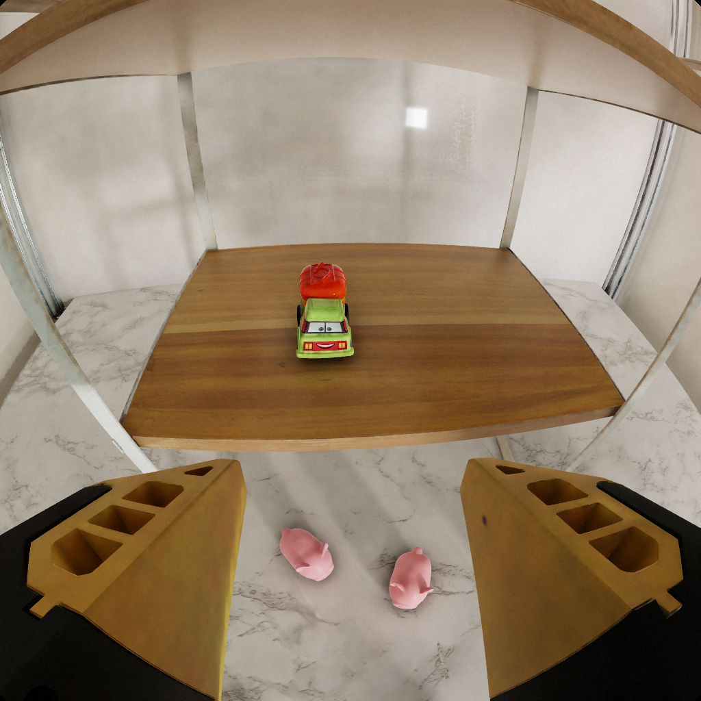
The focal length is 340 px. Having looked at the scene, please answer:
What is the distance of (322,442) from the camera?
5.88 inches

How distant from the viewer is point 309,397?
16.4 centimetres

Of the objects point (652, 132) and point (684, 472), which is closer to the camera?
point (684, 472)

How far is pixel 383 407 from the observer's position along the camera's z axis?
161 millimetres

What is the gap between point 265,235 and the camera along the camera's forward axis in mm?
499

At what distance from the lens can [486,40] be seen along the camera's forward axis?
8.4 centimetres

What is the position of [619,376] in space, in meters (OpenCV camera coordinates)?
(0.406, 0.039, 0.399)

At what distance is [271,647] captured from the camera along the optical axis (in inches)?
7.21

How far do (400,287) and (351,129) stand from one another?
12.03 inches

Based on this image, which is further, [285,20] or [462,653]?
[462,653]

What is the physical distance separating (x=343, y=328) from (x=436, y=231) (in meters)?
0.417

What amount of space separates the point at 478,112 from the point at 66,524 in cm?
55.8

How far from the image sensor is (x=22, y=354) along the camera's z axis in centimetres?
43.0

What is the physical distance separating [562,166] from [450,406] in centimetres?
53.1

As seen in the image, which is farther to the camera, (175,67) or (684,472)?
(684,472)

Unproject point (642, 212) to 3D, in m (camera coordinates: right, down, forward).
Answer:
(0.579, -0.273, 0.454)

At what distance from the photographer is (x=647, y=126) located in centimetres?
35.4
